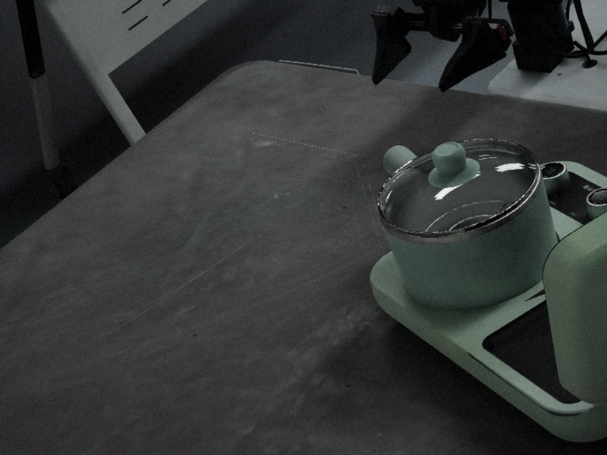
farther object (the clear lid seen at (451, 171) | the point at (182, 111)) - The point at (182, 111).
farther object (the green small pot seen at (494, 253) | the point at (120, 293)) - The point at (120, 293).
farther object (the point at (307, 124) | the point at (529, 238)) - The point at (307, 124).
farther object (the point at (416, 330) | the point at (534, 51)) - The point at (534, 51).
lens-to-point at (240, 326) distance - 1.83 m.
